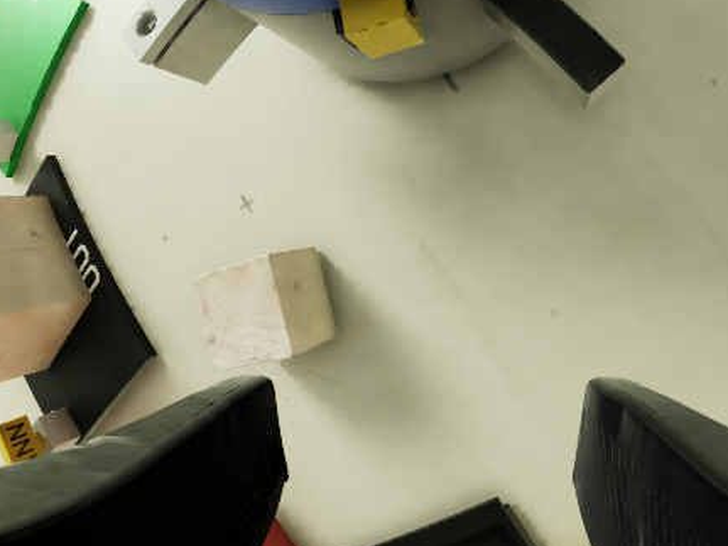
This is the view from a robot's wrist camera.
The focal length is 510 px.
Q1. camera to the pot at (497, 7) distance pls
A1. 5.2in

Q2. Tell me the distance from the camera to the small wooden cube at (262, 294).
A2. 7.2in

Q3. Quick one: the point at (684, 154) or the large pale wooden cube at (21, 306), which is farther out from the camera?
A3. the large pale wooden cube at (21, 306)

Q4. the depth at the point at (277, 95)?
A4. 8.7in

Q5. So how far is the pot at (497, 7) from the small wooden cube at (262, 294)?
A5. 4.9in

Q6. Straight-line distance, the point at (347, 518) to the large pale wooden cube at (21, 306)?
A6. 7.7in

Q7. Could you work out the distance between the point at (684, 154) and the point at (239, 181)?
A7. 7.6in

